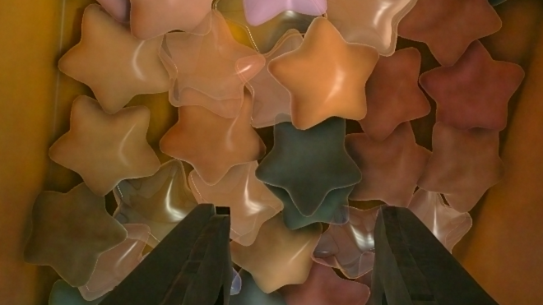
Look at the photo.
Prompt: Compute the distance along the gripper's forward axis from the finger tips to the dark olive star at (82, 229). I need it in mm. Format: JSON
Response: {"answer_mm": 10}

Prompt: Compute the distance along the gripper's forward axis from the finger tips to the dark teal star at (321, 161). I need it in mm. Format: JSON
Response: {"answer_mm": 15}

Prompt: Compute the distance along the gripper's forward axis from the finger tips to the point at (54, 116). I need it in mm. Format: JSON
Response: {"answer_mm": 23}

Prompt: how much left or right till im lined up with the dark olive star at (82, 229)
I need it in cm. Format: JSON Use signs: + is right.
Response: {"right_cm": -4.4}

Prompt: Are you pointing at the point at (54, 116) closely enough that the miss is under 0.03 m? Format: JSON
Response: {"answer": false}

